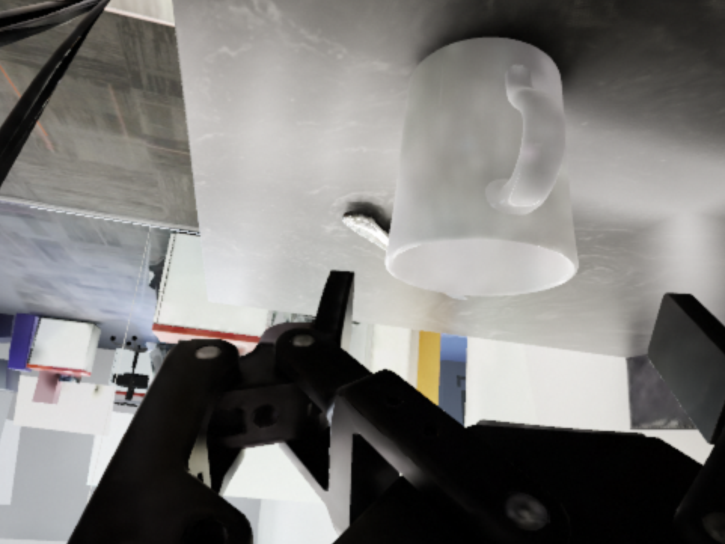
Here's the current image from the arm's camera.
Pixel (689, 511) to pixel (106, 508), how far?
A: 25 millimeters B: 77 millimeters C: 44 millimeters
B
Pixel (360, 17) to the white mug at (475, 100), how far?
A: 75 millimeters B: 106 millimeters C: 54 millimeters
C
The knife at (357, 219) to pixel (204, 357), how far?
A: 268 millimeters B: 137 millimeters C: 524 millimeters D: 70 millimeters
A
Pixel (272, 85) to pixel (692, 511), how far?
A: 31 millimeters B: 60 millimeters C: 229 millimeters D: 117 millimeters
C
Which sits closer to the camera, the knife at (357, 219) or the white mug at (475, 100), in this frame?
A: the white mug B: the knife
A
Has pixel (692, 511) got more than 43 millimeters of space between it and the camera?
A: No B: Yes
B
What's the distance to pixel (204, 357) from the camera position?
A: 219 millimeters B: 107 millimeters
B
